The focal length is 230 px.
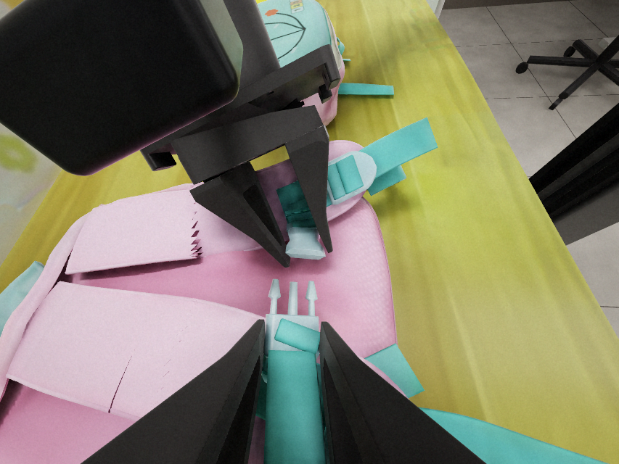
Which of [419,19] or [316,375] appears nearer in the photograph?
[316,375]

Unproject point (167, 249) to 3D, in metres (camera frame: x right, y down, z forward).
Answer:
(-0.111, 0.014, 0.174)

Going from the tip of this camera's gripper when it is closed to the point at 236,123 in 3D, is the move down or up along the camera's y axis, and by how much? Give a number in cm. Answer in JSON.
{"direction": "up", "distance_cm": 9.6}

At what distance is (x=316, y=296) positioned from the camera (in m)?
0.121

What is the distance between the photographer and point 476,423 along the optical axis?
0.105 m

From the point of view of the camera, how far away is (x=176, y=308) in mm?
135

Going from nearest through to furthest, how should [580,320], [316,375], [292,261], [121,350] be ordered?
[316,375]
[121,350]
[292,261]
[580,320]

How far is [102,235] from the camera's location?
0.601ft

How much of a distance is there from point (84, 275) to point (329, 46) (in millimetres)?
247

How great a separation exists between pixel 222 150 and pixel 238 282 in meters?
0.098

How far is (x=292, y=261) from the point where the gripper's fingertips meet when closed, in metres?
0.078

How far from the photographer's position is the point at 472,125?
1.028 ft

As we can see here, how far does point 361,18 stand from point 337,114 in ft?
0.942

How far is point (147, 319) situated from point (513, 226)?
0.321 meters

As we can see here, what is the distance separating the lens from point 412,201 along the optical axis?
10.28 inches

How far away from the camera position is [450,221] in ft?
0.815

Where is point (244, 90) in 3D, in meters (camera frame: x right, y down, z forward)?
(-0.029, -0.061, 0.100)

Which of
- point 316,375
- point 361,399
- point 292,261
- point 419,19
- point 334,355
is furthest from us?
point 419,19

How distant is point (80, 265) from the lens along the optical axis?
17.5 centimetres

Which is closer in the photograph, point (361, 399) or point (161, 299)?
point (361, 399)

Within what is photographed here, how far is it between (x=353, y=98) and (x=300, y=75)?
287 mm

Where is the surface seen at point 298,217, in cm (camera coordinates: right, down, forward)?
(-1.0, -1.0, 17.6)

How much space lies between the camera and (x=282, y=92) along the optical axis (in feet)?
0.370

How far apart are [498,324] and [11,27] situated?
0.917 feet

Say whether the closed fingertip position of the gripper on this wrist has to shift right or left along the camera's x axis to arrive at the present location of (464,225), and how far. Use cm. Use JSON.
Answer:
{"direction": "right", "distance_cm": 16.1}

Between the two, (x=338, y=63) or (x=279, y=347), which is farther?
(x=338, y=63)

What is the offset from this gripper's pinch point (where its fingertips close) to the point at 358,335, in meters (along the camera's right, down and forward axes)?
(0.039, 0.021, 0.047)
